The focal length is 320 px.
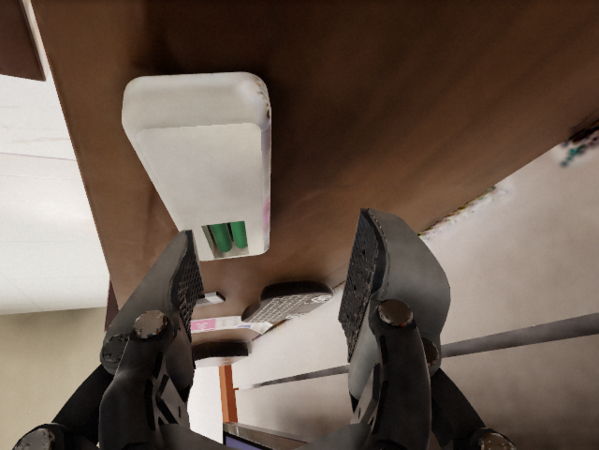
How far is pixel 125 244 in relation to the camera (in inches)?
8.60

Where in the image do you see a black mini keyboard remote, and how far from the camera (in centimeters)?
(301, 294), 35.7 centimeters

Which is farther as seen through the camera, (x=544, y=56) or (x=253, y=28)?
(x=544, y=56)

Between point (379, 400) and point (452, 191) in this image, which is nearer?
point (379, 400)

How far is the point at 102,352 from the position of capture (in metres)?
0.078

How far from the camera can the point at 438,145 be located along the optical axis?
0.182m

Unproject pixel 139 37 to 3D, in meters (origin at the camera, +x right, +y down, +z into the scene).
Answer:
(-0.051, -0.060, 0.098)

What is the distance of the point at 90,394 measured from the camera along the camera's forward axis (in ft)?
0.250

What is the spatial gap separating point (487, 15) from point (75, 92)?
15.0 cm

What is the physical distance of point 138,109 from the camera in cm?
10.3

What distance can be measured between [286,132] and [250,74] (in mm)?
38

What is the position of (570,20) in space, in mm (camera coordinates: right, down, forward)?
(101, -77, 126)

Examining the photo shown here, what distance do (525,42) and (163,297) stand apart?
0.539ft

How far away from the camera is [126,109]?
0.104 meters

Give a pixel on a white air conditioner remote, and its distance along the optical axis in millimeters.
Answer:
(191, 142), 114 millimeters

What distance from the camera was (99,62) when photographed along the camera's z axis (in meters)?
0.102

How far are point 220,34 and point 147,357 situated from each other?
0.323ft

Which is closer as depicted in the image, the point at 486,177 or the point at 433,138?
the point at 433,138

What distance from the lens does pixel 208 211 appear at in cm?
15.9
